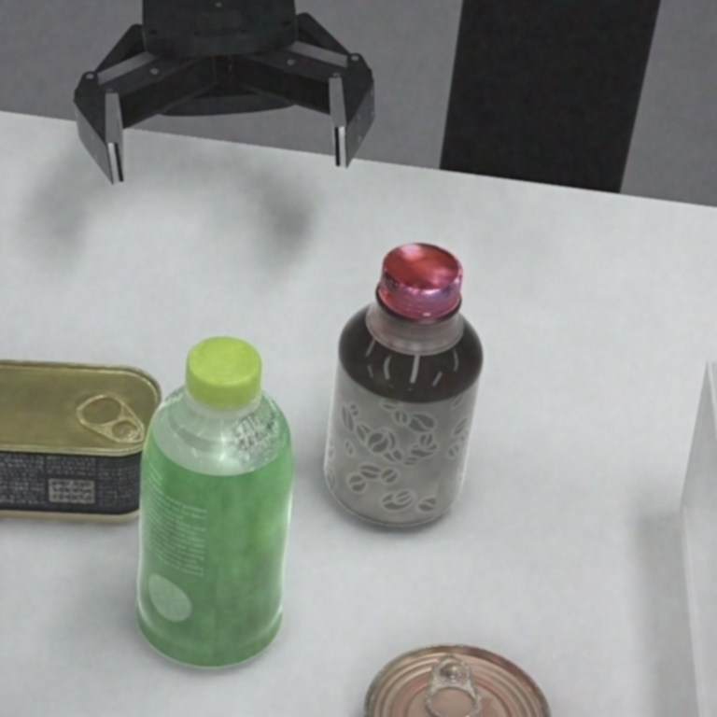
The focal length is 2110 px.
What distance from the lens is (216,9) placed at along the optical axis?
3.558ft

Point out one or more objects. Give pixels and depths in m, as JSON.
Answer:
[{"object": "green bottle", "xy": [202, 489], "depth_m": 0.837}, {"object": "dark bottle", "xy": [404, 397], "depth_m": 0.920}]

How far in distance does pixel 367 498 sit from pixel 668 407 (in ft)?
0.61

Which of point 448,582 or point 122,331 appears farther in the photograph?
point 122,331

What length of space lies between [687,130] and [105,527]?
5.908 ft

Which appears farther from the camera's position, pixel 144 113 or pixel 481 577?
pixel 144 113

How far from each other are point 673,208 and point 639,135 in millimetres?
1466

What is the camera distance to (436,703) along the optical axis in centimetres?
87.2

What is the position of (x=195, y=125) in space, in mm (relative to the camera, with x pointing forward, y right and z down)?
(2560, -197, -282)

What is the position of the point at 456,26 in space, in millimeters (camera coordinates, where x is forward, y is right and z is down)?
(2783, 130, -437)

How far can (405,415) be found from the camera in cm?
92.7

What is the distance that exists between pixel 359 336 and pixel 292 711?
0.17 m

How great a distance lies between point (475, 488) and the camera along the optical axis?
1008 millimetres

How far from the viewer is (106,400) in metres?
0.96

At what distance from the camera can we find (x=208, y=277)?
110.7 centimetres

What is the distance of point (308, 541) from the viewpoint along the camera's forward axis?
3.191ft

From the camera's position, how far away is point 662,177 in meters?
2.57
